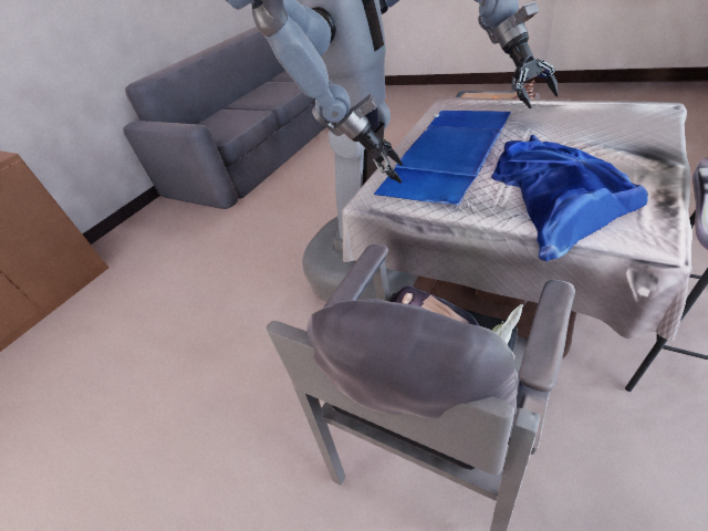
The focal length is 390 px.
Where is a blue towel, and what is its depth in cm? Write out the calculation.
Position in the image: (443, 190)
Edge pixels: (383, 181), (466, 191)
Size in pixels = √((466 - 383)² + (191 - 181)²) = 84 px
True size ≈ 28.7 cm
Depth = focal length × true size / size in pixels = 390 × 28.7 / 84 = 133.2 cm
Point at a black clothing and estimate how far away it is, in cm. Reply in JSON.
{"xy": [417, 297], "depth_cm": 109.4}
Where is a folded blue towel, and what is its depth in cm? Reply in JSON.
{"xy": [436, 145], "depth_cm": 148.9}
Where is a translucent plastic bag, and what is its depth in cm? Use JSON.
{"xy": [502, 330], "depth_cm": 103.8}
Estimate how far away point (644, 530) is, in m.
1.130
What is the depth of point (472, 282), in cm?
123.7
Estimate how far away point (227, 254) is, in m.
2.472
